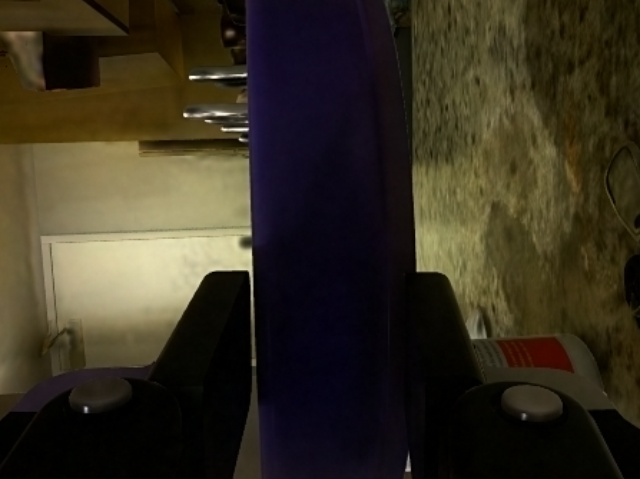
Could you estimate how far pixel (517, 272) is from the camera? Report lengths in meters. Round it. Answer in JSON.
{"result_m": 0.36}
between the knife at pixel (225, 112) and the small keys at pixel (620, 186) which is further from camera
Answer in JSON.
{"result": "knife"}
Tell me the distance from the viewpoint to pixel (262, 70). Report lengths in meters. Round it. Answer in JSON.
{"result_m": 0.11}
